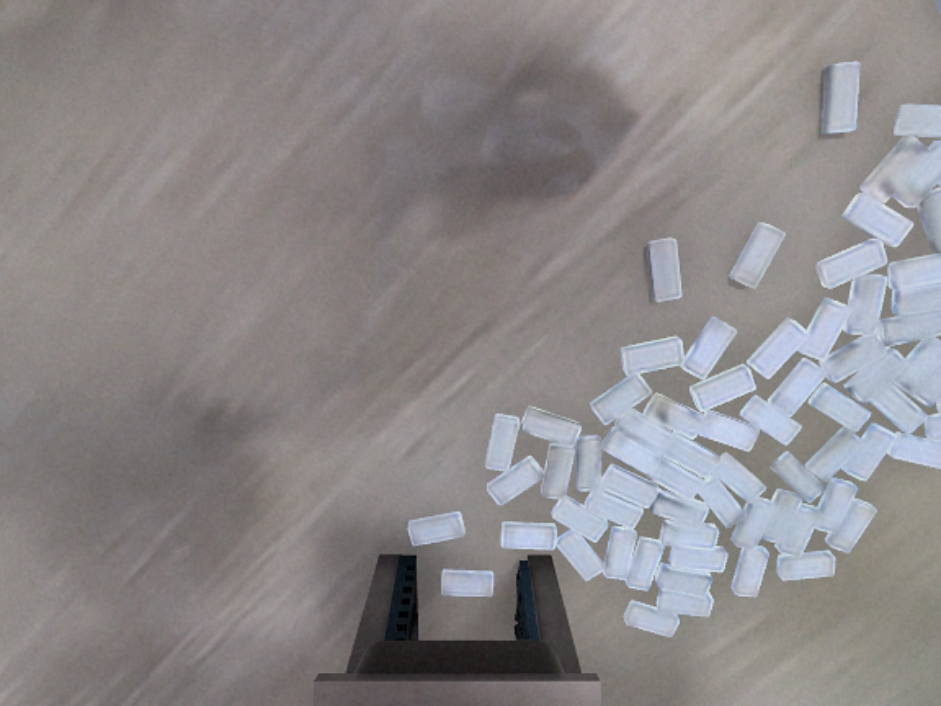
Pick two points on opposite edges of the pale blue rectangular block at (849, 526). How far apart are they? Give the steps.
Actual span ≈ 1.3 cm
Edge pixels: (835, 549), (866, 501)
Span in the image = √((866 - 835)² + (549 - 501)²) = 57 px
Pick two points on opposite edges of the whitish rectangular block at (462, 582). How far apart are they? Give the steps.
Actual span ≈ 1.2 cm
Edge pixels: (441, 582), (493, 584)
Span in the image = √((493 - 441)² + (584 - 582)²) = 52 px
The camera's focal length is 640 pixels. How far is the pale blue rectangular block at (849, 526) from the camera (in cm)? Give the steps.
Depth = focal length · actual span / span in the image = 640 · 1.3 / 57 = 14.6 cm
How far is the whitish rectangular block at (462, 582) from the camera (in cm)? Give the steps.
Depth = focal length · actual span / span in the image = 640 · 1.2 / 52 = 14.8 cm
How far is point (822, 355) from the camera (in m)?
0.14
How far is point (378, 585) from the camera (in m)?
0.14
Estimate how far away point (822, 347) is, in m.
0.14
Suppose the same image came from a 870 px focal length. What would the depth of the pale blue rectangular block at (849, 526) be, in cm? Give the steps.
Depth = focal length · actual span / span in the image = 870 · 1.3 / 57 = 19.8 cm
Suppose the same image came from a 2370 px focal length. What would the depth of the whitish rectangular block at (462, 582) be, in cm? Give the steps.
Depth = focal length · actual span / span in the image = 2370 · 1.2 / 52 = 54.7 cm
